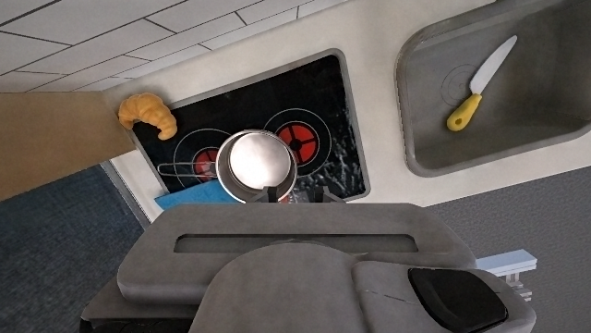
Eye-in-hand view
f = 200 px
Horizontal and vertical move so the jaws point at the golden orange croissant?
Left by 157 millimeters, then up by 77 millimeters.
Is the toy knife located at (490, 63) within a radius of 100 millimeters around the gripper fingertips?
Nope.
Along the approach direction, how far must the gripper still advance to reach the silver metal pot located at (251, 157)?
Roughly 62 millimeters.
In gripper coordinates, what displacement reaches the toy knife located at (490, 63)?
Right by 276 millimeters, then up by 133 millimeters, then forward by 131 millimeters.
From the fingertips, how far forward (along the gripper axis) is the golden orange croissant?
Roughly 45 millimeters.
